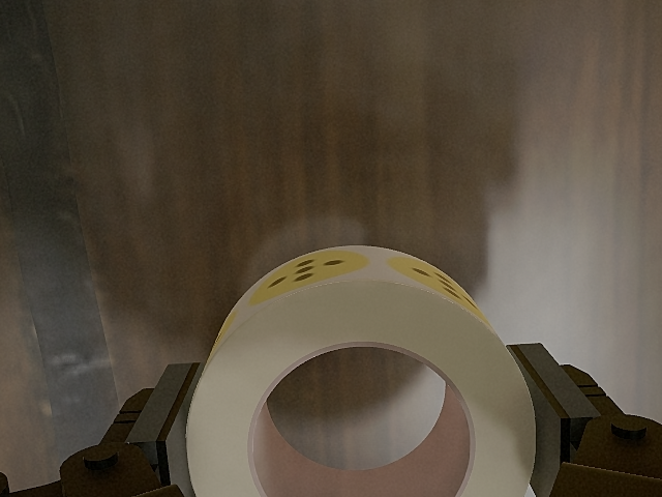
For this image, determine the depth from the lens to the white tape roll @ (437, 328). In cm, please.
Along the camera's viewing axis, the white tape roll @ (437, 328) is 12.7 cm out.
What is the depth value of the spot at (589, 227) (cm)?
The spot at (589, 227) lies at roughly 17.5 cm from the camera.
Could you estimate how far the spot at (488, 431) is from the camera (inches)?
The spot at (488, 431) appears at a camera distance of 5.2 in.
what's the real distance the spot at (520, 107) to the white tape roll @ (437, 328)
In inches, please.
Straight-line distance, the spot at (520, 107) to the white tape roll @ (437, 328): 2.6 in.
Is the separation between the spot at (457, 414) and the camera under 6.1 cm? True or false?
False
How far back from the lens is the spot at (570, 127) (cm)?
The depth of the spot at (570, 127) is 17.0 cm.
